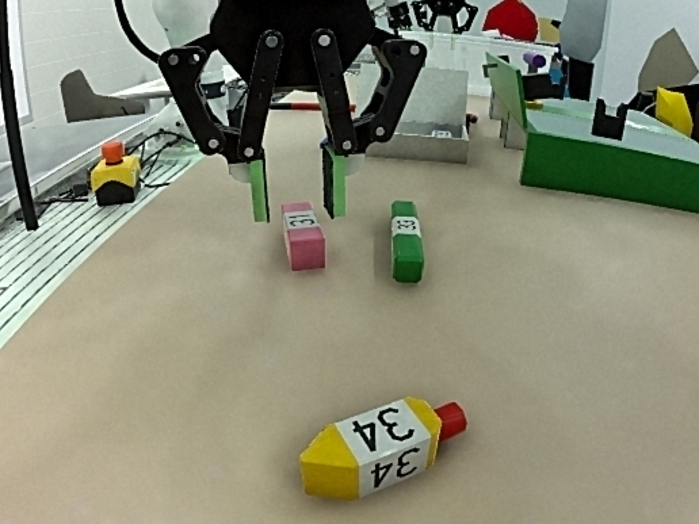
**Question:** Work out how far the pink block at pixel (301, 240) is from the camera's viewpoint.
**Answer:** 9.6 inches

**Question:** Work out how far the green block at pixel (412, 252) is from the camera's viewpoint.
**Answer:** 9.4 inches

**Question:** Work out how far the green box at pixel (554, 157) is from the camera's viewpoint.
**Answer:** 14.5 inches

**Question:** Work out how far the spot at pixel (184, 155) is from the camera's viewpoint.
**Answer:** 37.2 inches

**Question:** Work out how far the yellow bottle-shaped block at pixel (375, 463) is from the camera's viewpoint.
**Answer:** 4.9 inches

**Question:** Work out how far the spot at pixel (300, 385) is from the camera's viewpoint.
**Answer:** 7.0 inches

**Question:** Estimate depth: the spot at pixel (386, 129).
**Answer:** 9.5 inches

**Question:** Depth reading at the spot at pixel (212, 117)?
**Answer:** 9.4 inches

